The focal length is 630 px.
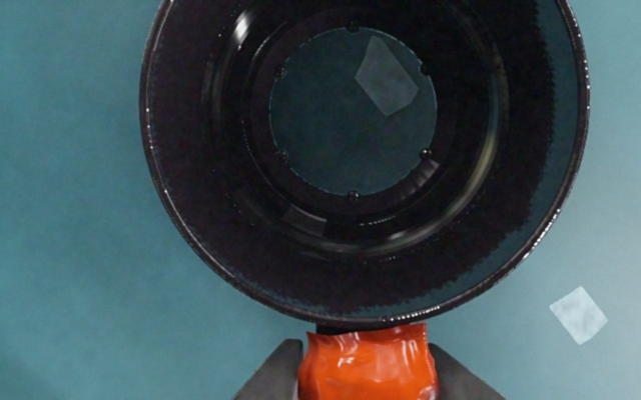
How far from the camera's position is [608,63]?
17.2 cm

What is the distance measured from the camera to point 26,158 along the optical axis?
17.5cm

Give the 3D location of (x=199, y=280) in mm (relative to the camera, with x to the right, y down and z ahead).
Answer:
(-35, 23, 180)

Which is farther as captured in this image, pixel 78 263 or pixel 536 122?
pixel 78 263

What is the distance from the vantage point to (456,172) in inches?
5.53

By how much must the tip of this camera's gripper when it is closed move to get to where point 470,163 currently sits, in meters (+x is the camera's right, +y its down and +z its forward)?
(0.025, -0.038, 0.016)

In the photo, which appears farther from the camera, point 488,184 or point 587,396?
point 587,396

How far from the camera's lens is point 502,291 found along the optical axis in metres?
0.18

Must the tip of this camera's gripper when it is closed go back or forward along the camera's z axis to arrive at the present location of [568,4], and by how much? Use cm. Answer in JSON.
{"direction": "back", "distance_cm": 2.4}

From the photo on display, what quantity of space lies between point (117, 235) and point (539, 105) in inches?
4.67

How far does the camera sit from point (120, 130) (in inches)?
6.86

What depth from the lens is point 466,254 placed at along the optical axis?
0.12 metres

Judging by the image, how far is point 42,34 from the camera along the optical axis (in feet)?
0.56

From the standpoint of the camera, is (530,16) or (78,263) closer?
(530,16)

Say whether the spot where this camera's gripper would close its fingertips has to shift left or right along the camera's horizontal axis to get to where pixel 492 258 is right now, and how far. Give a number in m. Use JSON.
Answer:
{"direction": "right", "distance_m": 0.023}

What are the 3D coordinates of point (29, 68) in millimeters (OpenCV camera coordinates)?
(-79, -36, 172)

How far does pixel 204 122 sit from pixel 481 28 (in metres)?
0.06

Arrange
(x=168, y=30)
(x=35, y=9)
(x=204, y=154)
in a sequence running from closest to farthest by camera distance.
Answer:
(x=168, y=30) < (x=204, y=154) < (x=35, y=9)

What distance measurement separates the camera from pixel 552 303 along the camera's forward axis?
0.596ft

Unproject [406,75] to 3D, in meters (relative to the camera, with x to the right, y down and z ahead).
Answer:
(0.023, -0.034, 0.172)

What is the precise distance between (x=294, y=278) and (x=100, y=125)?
84 millimetres

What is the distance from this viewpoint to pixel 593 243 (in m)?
0.18

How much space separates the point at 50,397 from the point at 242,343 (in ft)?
0.19

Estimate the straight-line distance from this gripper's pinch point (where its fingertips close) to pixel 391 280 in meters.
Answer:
0.01

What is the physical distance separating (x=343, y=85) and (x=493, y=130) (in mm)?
50

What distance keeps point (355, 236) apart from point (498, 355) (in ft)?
0.23

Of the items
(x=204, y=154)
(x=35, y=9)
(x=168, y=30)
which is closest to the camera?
(x=168, y=30)
